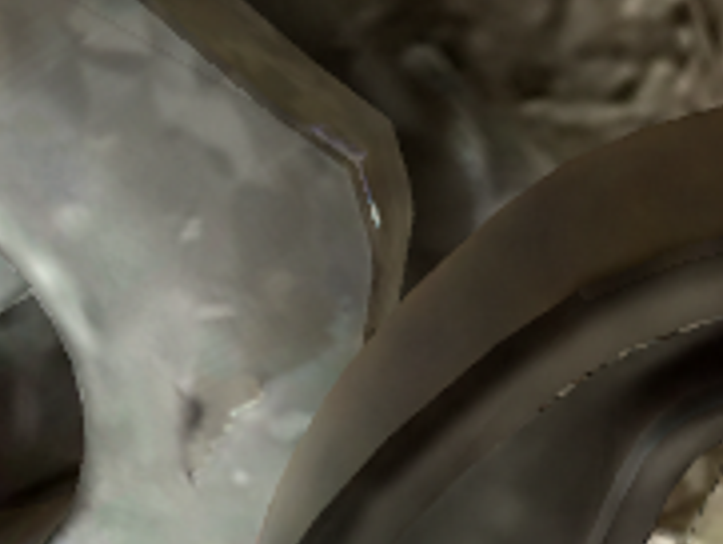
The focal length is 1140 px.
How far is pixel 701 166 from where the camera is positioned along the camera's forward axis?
0.097 metres

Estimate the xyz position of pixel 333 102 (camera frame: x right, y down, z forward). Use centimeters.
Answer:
(-0.4, -2.5, 16.8)

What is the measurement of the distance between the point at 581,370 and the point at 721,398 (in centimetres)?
1.3

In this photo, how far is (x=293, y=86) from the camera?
0.164 meters

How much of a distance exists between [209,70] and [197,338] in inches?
1.57

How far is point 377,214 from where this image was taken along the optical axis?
0.160 meters

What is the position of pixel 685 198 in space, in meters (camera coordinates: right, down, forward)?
(0.027, -0.006, 0.094)

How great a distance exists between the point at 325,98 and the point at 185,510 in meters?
0.068

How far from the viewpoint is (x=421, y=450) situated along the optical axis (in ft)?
0.323

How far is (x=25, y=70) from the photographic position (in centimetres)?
16.0

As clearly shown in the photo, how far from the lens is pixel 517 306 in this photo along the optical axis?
0.315 ft

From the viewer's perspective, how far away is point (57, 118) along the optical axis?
161 millimetres

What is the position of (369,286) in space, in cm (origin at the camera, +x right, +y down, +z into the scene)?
(0.1, 0.2, 16.1)

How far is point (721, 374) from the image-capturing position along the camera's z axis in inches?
3.83

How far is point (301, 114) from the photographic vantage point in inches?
6.20
